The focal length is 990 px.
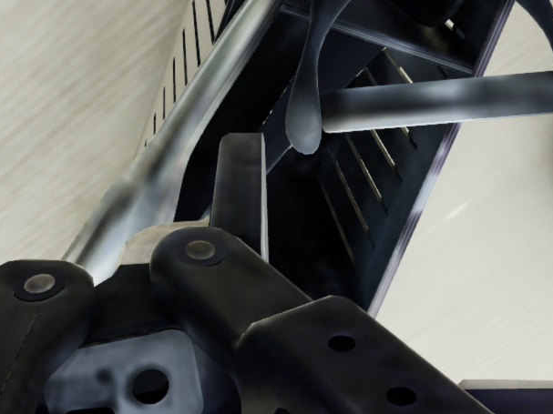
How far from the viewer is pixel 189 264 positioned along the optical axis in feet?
0.379

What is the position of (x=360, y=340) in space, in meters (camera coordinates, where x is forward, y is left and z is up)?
(0.094, -0.008, -0.013)

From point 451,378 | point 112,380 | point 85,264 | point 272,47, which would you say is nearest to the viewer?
point 112,380

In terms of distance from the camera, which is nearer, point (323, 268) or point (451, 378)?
point (323, 268)

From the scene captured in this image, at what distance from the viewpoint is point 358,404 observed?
0.085 m

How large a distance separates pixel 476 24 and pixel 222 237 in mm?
135

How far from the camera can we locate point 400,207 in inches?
9.95

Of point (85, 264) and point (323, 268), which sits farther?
point (323, 268)

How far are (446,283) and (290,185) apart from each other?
0.101 metres

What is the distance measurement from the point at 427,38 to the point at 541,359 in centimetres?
21.6

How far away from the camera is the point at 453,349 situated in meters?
0.407

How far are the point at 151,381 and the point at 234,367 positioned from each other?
0.019 metres

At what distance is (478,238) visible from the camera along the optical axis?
38.4 cm

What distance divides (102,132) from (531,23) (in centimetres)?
15.5

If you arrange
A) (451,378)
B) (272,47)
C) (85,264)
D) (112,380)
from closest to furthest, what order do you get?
(112,380)
(85,264)
(272,47)
(451,378)

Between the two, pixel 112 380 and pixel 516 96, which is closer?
pixel 112 380

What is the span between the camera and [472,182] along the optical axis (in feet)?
1.223

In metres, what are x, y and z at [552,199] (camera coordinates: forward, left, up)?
(0.381, -0.106, 0.003)

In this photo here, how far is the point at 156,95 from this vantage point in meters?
0.332

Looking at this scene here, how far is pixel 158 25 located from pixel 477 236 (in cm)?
14.8

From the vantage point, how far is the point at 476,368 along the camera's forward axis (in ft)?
1.355

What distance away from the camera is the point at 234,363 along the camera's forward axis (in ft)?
0.335

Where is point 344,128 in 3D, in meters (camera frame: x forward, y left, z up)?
(0.202, -0.014, 0.016)
